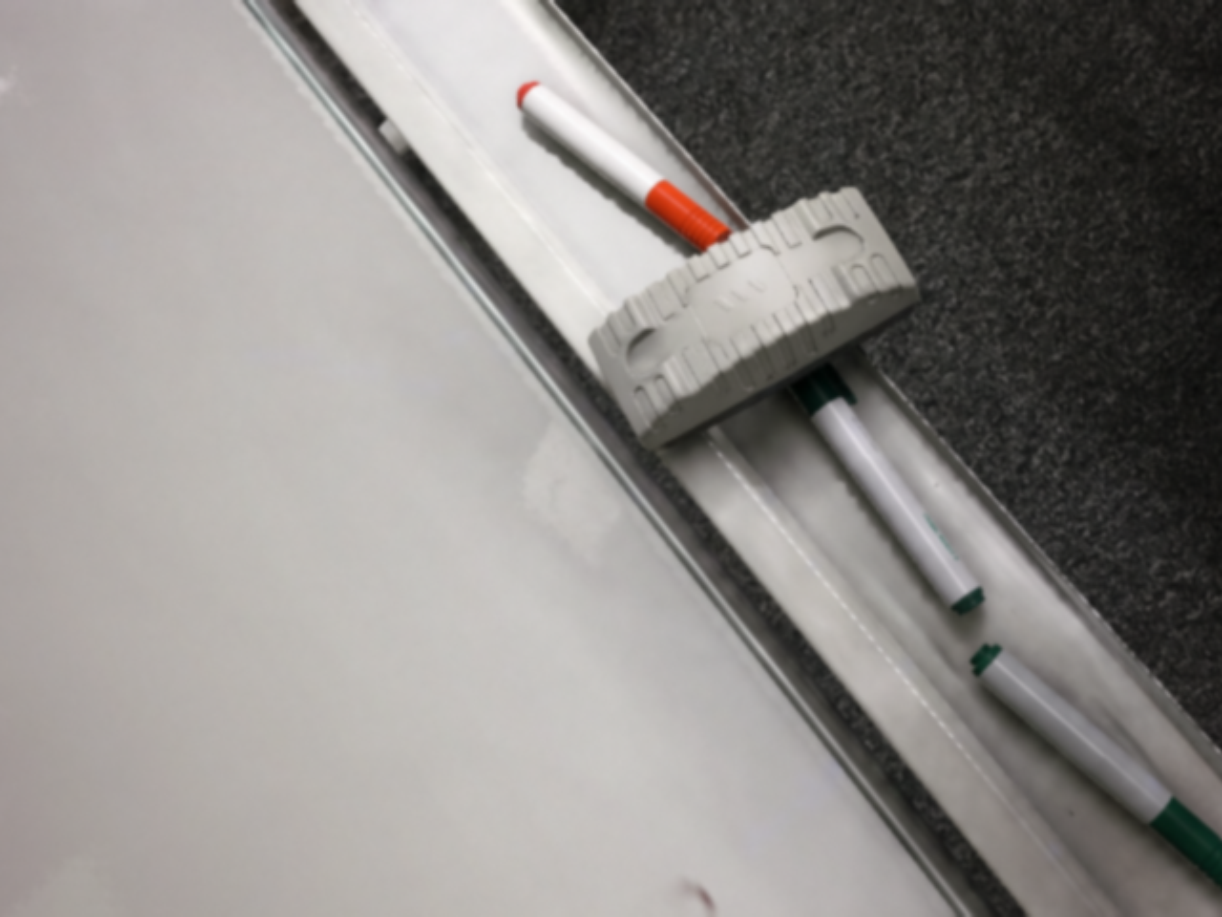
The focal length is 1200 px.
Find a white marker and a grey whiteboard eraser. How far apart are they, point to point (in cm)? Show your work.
White marker: at (884, 478), depth ~ 52.6 cm
Grey whiteboard eraser: at (749, 293), depth ~ 49.6 cm
Offset in the image plane ~ 9.8 cm
Depth offset = 52.6 - 49.6 = 3.0 cm
Total distance = sqrt(offset in the image plane**2 + depth offset**2) = sqrt(9.8**2 + 3.0**2) = 10.2 cm
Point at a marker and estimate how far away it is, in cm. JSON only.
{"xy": [995, 669], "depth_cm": 50.5}
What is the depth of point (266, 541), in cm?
18.0
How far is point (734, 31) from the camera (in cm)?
129.8
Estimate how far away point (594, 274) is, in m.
0.60
